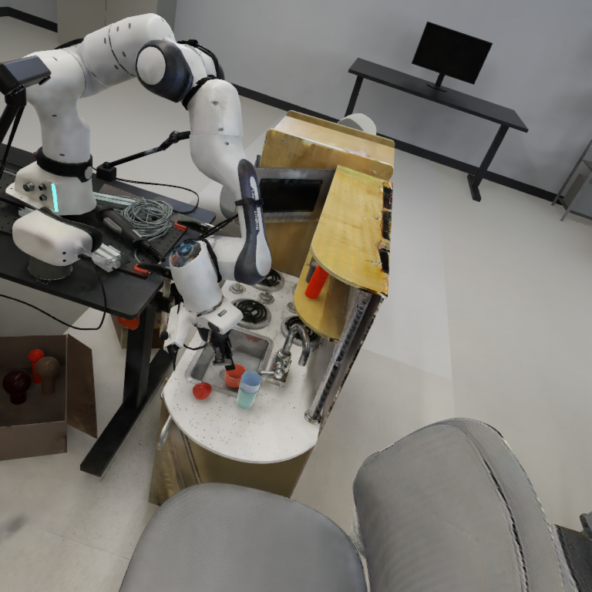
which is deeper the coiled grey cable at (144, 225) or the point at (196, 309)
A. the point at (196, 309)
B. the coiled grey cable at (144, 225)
B
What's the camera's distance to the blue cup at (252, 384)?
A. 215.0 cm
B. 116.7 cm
B
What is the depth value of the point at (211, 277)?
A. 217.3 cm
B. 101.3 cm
B
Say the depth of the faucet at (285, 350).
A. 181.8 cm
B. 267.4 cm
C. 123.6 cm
C
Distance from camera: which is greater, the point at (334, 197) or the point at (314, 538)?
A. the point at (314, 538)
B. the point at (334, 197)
B
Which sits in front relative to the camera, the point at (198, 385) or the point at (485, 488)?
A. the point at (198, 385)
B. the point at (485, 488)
B
